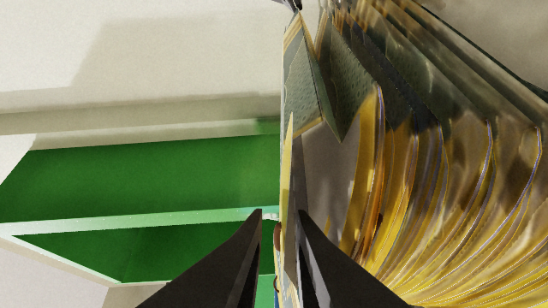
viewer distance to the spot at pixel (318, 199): 146 mm
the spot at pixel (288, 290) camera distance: 312 mm
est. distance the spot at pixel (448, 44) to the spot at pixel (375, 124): 76 mm
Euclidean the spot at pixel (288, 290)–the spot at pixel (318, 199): 224 mm
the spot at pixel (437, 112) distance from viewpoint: 95 mm
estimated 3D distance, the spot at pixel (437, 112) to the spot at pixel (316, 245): 71 mm
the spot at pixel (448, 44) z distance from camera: 110 mm
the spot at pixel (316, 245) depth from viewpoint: 74 mm
